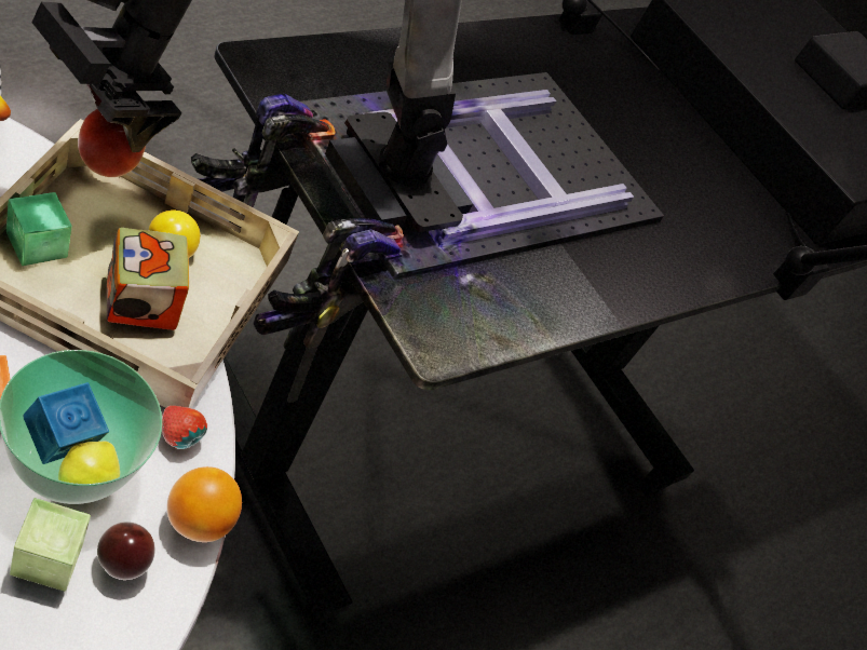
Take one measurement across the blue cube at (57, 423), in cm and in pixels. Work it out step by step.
True size ≈ 7.5 cm
Edge pixels: (30, 436), (99, 406)
Size in the image = √((99 - 30)² + (436 - 406)²) = 75 px
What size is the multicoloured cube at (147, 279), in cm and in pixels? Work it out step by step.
True size ≈ 10.5 cm
Edge pixels: (142, 326), (154, 231)
Size in the image = √((154 - 142)² + (326 - 231)²) = 96 px
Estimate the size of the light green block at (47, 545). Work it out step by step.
True size ≈ 7.5 cm
Edge pixels: (36, 582), (61, 505)
Size in the image = √((61 - 36)² + (582 - 505)²) = 81 px
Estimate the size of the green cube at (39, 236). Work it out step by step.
True size ≈ 7.5 cm
Edge pixels: (33, 195), (44, 262)
Size in the image = √((44 - 33)² + (262 - 195)²) = 68 px
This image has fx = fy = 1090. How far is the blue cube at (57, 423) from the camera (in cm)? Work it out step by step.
Depth = focal length · true size / size in the image = 1090 · 7.5 / 75 = 109.0 cm
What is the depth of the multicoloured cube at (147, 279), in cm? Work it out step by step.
Depth = focal length · true size / size in the image = 1090 · 10.5 / 96 = 119.2 cm
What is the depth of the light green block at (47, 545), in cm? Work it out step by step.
Depth = focal length · true size / size in the image = 1090 · 7.5 / 81 = 100.9 cm
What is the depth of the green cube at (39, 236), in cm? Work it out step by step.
Depth = focal length · true size / size in the image = 1090 · 7.5 / 68 = 120.2 cm
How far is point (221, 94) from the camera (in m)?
2.677
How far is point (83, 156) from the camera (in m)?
1.226
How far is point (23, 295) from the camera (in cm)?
113.2
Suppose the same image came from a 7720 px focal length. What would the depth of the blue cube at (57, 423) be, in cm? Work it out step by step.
Depth = focal length · true size / size in the image = 7720 · 7.5 / 75 = 772.0 cm
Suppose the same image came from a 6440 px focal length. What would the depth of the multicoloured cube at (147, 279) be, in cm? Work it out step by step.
Depth = focal length · true size / size in the image = 6440 · 10.5 / 96 = 704.4 cm
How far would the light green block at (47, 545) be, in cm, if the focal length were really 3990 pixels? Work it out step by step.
Depth = focal length · true size / size in the image = 3990 · 7.5 / 81 = 369.4 cm
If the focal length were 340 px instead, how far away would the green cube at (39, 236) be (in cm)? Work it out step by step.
Depth = focal length · true size / size in the image = 340 · 7.5 / 68 = 37.5 cm
